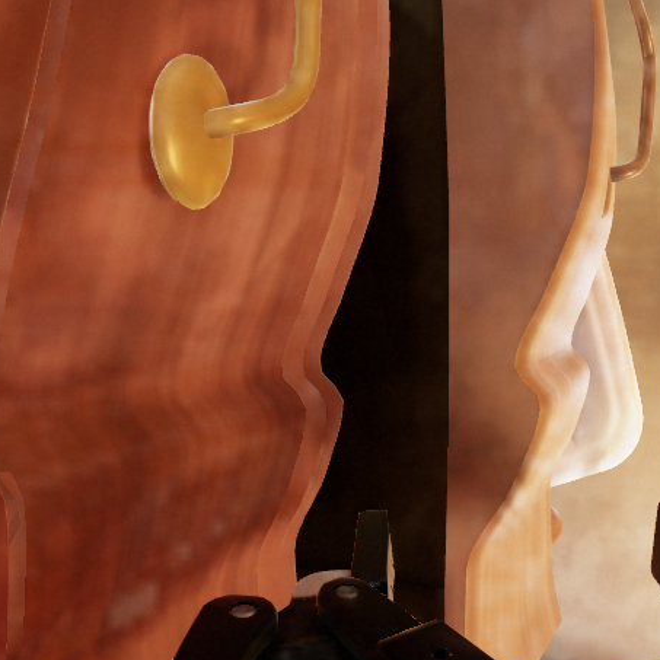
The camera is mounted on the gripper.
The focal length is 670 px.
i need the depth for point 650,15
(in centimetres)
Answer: 49.2
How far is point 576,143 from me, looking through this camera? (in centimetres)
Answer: 15.7
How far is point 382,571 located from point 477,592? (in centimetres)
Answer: 6.4
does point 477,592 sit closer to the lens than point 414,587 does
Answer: Yes
